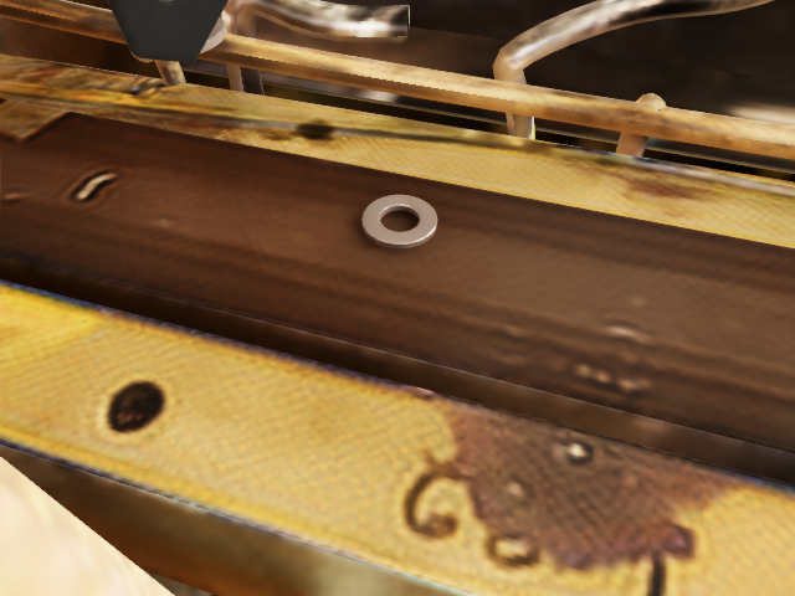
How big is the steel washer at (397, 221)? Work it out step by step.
True span ~ 2.3 cm
Edges: (361, 221), (436, 221)
Apparent span = 436 - 361 = 75 px
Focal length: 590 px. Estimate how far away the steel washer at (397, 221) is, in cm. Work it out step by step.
Distance from the camera = focal length * true span / apparent span = 590 * 2.3 / 75 = 18.1 cm
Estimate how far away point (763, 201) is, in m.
0.203
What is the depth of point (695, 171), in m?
0.215
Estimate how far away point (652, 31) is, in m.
0.309
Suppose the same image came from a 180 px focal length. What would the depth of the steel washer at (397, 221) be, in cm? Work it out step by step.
Distance from the camera = focal length * true span / apparent span = 180 * 2.3 / 75 = 5.5 cm
